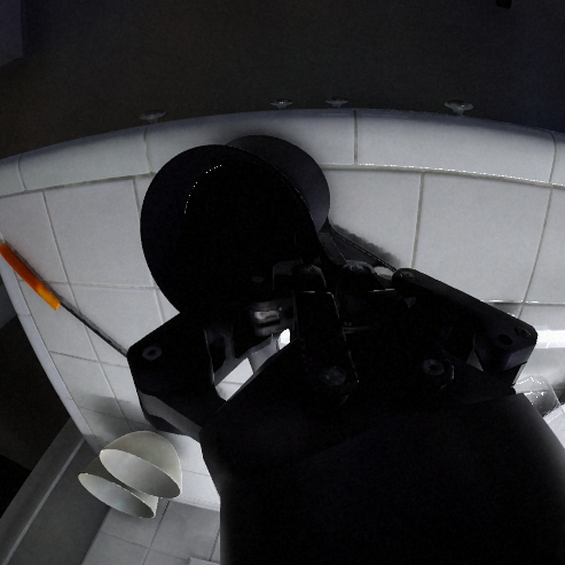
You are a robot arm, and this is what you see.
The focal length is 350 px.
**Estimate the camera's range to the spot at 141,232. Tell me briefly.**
Estimated at 160 mm.

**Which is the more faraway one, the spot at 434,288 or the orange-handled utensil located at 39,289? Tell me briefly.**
The orange-handled utensil located at 39,289 sits farther back.

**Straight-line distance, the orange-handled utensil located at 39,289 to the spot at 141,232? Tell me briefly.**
I get 260 mm.

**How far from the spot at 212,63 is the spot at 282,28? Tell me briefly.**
Somewhere around 262 mm.

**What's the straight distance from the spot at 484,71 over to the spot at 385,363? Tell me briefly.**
Best guess: 1229 mm.

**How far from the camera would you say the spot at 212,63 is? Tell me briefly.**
It's 988 mm away.

